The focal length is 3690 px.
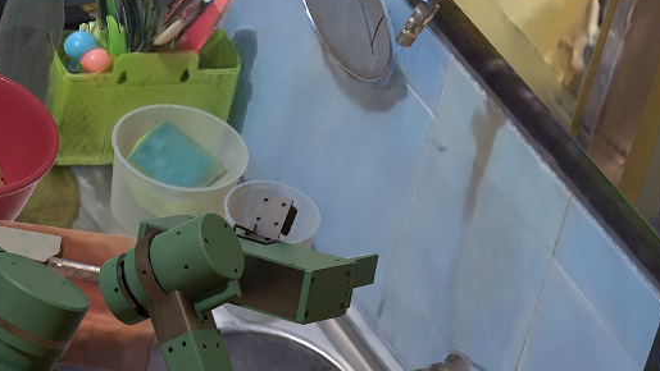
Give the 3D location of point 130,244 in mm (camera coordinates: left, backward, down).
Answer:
(187, -3441, 56)

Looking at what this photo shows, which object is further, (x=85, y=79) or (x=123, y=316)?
(x=85, y=79)

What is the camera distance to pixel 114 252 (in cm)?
342.5

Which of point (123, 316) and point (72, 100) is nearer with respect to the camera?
point (123, 316)

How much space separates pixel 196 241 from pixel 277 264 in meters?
0.163

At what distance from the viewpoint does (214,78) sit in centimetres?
357.4

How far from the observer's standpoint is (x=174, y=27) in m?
3.501

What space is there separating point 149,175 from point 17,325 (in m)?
0.751

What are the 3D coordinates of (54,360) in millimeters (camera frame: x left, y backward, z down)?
(209, -2802, 133)

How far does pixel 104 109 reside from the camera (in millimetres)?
3558

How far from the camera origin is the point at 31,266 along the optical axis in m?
2.819

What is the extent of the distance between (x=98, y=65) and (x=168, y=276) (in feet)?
2.937

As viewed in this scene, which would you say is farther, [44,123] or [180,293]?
[44,123]

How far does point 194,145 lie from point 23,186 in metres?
0.198

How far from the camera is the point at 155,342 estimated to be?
3.423m

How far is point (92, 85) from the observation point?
139.15 inches

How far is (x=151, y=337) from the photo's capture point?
3.349 metres

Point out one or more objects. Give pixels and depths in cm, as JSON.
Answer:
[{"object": "bottle", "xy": [31, 64], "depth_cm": 352.7}]
